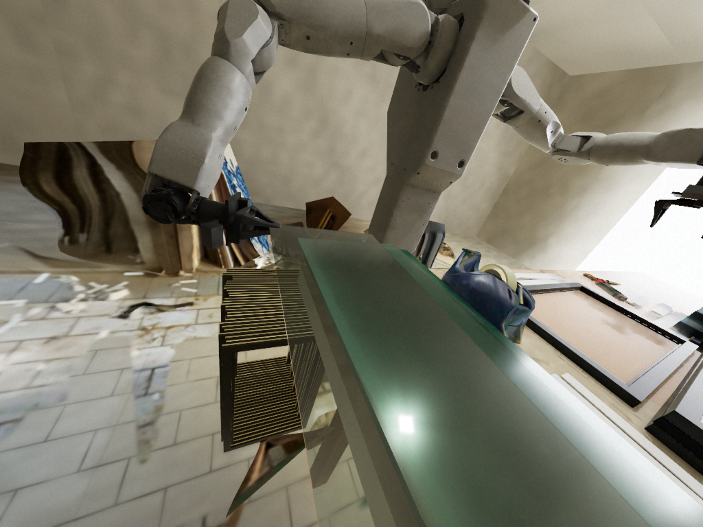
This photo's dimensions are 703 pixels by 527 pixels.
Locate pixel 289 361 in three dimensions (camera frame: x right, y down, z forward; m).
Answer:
(-0.340, 0.535, 1.218)

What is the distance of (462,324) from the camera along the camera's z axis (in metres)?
0.370

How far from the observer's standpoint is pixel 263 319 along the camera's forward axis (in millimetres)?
690

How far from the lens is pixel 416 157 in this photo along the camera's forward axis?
29.28 inches

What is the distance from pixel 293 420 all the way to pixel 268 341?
2.016ft

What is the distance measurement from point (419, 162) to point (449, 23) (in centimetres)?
34.5

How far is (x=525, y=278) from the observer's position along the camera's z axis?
32.25 inches

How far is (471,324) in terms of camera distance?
37.5 cm

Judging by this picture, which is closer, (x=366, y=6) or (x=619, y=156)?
(x=366, y=6)

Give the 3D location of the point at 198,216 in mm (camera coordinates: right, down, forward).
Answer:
(-307, -95, 447)

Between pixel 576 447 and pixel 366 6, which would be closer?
pixel 576 447

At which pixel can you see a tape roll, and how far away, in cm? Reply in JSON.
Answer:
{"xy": [511, 280], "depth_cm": 44.7}

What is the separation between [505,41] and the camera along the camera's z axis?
59.8 centimetres

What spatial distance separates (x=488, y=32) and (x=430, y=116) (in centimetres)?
21.2

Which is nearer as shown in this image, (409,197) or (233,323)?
(233,323)

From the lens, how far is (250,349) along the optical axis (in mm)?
613

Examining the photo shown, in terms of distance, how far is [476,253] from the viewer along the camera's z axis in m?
0.554

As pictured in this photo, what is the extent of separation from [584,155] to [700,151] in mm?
288
